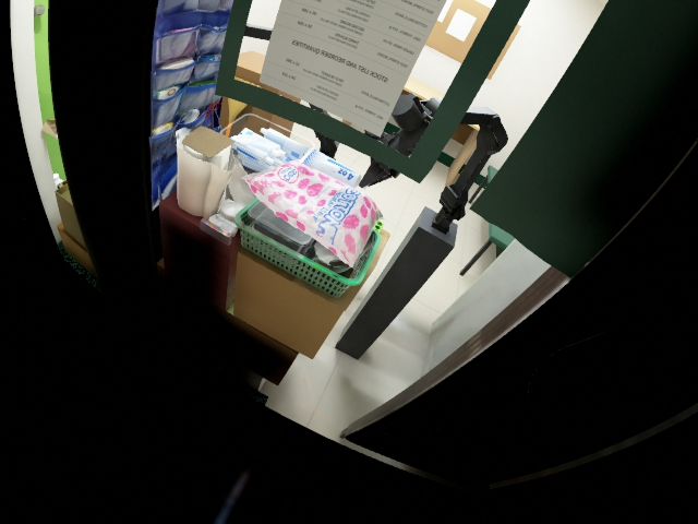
Input: distance from camera to the spot at pixel column 84, row 15, in cm? Round it.
Output: 45 cm
Input: distance from camera to the green basket at column 299, row 271, in cm? Round it.
Output: 74 cm
Input: distance from camera to the brown shipping carton at column 290, row 302, in cm? Round it.
Output: 80 cm
Input: distance from camera to the spot at pixel column 151, row 248, in cm? Round it.
Output: 92 cm
Input: distance from camera to the spot at pixel column 450, row 346, in cm? Round it.
Output: 160 cm
Input: distance from camera to the spot at pixel column 383, row 205, in cm? Round it.
Output: 270 cm
